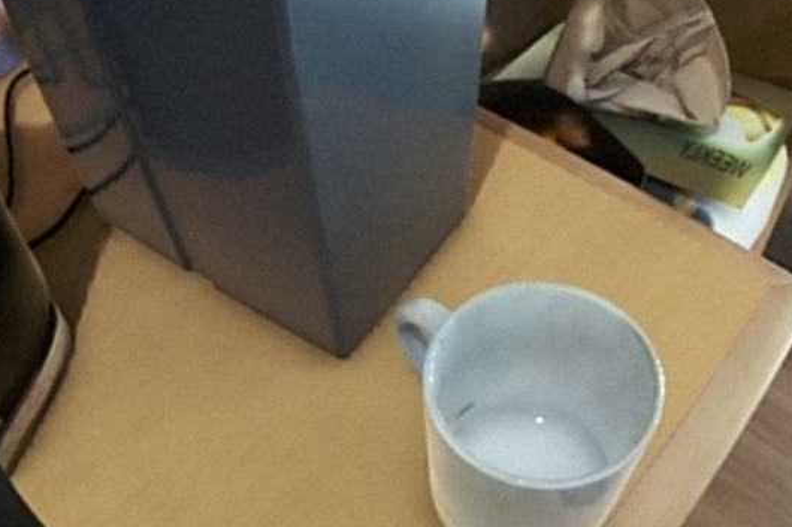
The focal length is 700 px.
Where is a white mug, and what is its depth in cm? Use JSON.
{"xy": [529, 429], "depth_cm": 28.3}
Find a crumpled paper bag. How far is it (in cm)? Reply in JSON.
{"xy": [644, 57], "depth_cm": 85.6}
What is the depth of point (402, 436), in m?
0.286
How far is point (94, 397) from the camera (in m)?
0.296
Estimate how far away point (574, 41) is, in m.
0.927
